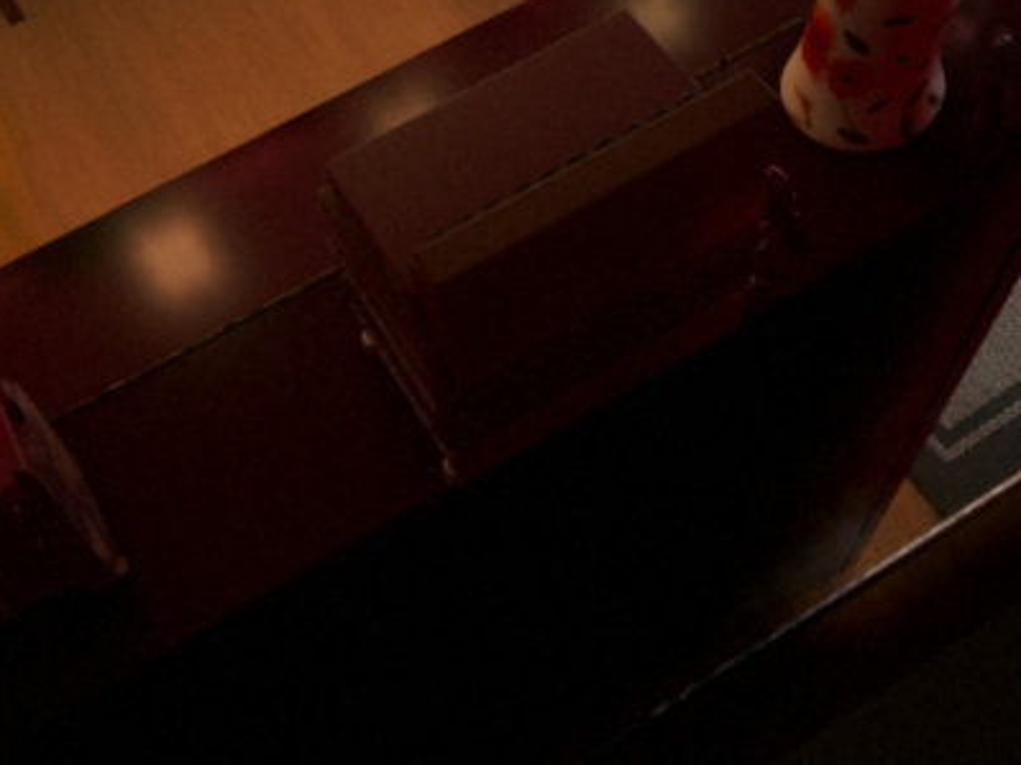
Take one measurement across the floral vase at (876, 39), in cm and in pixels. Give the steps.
True span ≈ 10.5 cm
Edges: (808, 22), (938, 55)
Span in pixels = √((938 − 808)² + (55 − 22)²) = 134 px
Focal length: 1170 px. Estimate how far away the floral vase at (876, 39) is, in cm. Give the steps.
Depth = focal length × true span / span in pixels = 1170 × 10.5 / 134 = 91.7 cm
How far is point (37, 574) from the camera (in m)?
0.780
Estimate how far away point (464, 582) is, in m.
1.083
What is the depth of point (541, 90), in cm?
75.6
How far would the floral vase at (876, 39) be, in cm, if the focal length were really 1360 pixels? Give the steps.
Depth = focal length × true span / span in pixels = 1360 × 10.5 / 134 = 106.6 cm
